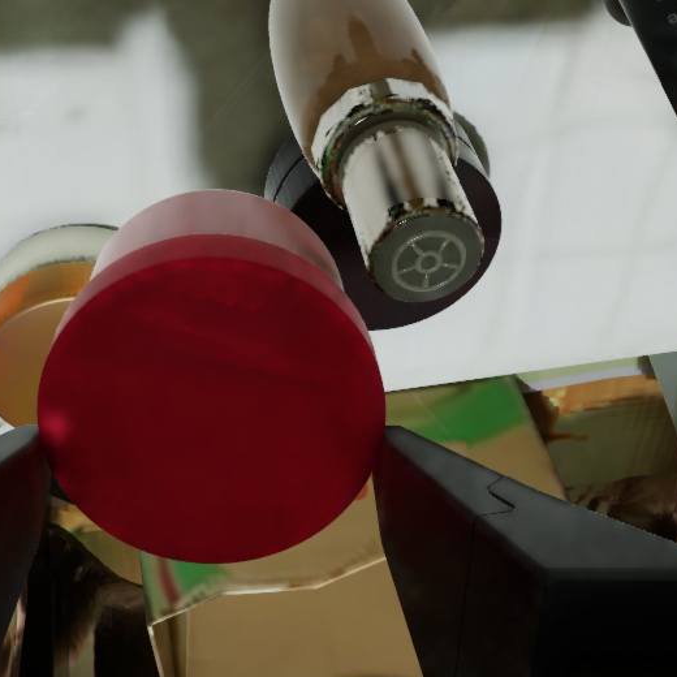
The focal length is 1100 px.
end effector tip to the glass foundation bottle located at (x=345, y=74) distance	0.113 m
